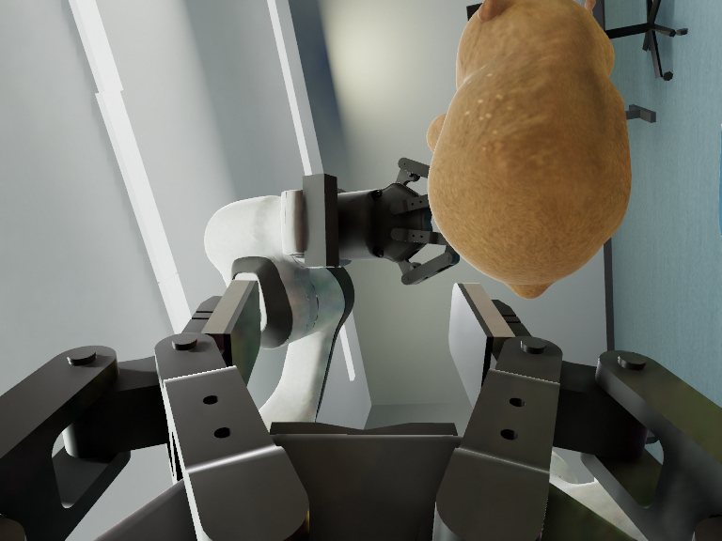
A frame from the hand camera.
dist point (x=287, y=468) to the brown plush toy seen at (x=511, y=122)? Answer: My estimate is 30.3 cm.
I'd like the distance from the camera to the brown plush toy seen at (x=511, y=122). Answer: I'd say 32.9 cm.
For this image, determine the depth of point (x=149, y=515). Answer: It's roughly 7.0 cm from the lens.
